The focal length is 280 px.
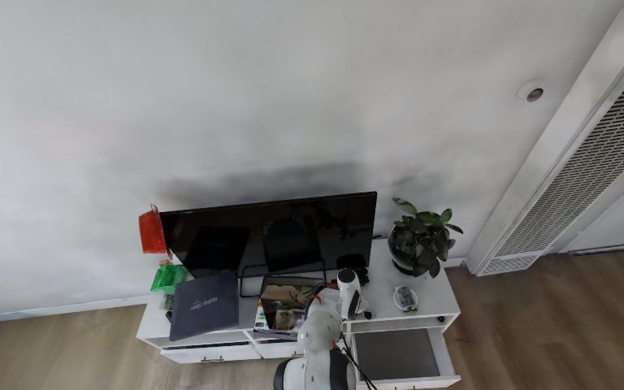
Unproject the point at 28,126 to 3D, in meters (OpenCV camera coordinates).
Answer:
(-1.022, -0.248, 1.002)

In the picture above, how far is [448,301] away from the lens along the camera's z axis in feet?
4.565

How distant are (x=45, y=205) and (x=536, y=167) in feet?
7.528

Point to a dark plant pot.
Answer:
(418, 254)

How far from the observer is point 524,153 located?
1310 millimetres

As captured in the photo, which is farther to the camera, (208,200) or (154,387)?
(154,387)

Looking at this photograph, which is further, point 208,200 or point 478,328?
point 478,328

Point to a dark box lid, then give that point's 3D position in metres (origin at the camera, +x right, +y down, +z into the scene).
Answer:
(211, 305), at (-0.484, 0.531, 1.339)

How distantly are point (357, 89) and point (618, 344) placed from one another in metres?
2.251

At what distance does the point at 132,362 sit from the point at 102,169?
1468 millimetres

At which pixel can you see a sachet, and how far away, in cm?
[405, 301], 138.7 cm

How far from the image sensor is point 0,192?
1221 mm

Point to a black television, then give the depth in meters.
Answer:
(192, 236), 1.235 meters

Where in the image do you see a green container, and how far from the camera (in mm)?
(162,275), 1542 mm

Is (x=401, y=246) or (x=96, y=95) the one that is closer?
(x=96, y=95)

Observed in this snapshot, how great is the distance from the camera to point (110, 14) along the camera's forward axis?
0.776 metres

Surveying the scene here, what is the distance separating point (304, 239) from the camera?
1.299 metres

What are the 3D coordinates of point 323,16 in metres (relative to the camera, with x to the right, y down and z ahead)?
(0.035, -0.530, 0.825)

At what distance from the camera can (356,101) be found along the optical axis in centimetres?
104.0

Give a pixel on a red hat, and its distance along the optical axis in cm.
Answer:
(151, 245), 111.1 cm

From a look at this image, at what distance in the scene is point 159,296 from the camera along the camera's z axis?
1.552m

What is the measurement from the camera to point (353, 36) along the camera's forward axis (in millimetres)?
873

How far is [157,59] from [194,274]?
1.047 metres
